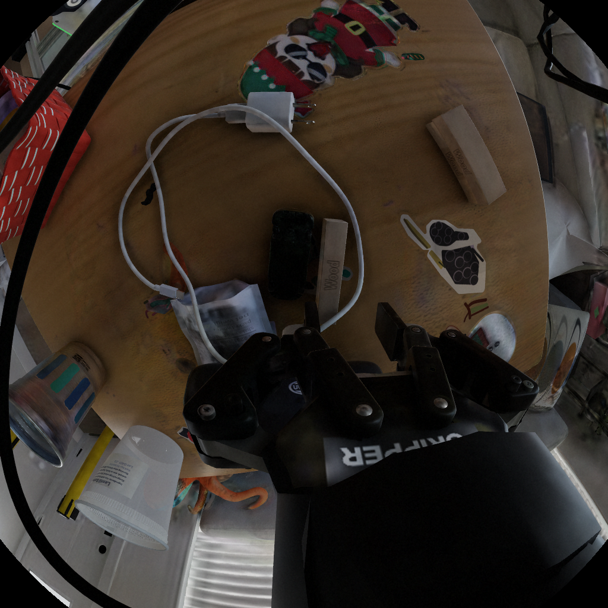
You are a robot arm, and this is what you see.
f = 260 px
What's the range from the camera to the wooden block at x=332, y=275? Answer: 18.0 cm
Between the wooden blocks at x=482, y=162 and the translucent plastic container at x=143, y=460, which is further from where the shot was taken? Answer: the translucent plastic container
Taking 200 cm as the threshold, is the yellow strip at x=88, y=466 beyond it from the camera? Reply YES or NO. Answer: NO
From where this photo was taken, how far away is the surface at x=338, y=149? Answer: 16.9 cm
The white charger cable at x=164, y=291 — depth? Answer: 18.8 cm
